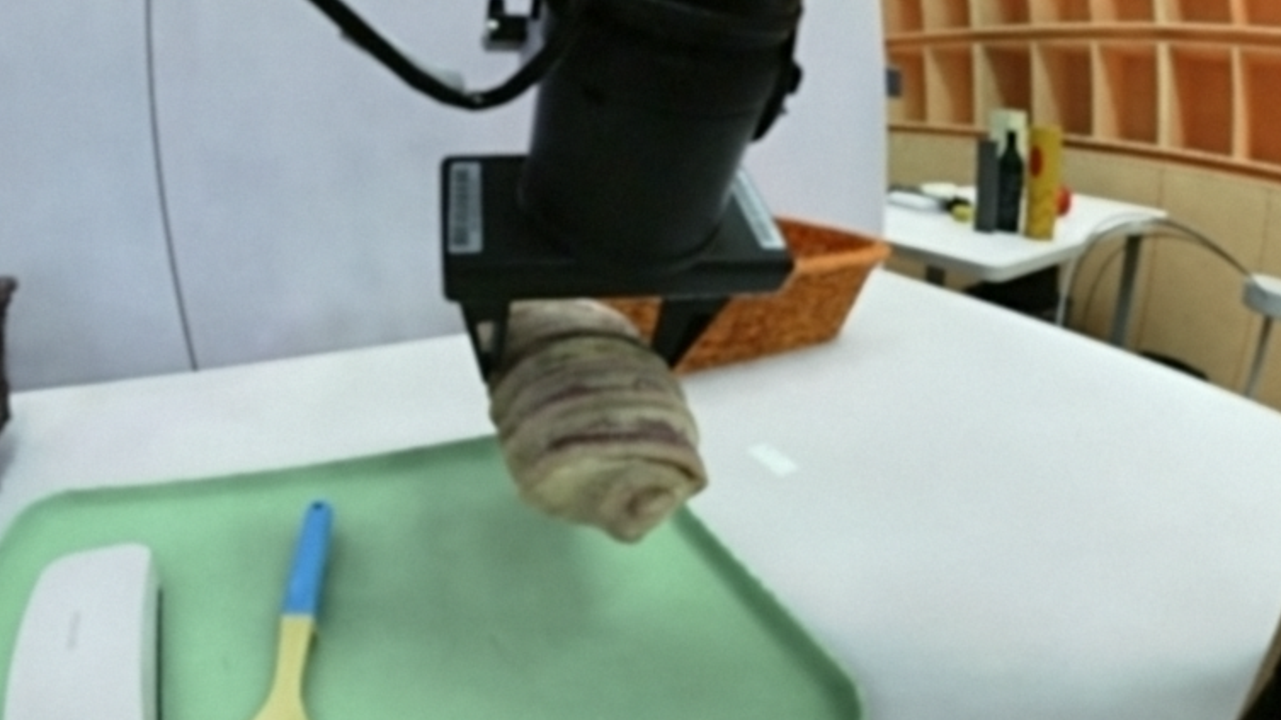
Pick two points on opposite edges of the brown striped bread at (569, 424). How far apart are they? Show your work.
Actual size ≈ 6.5 cm
Edge pixels: (500, 450), (680, 385)
Apparent size = √((680 − 500)² + (450 − 385)²) = 191 px
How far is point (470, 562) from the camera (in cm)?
26.0
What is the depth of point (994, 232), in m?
0.897
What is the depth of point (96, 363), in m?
0.477
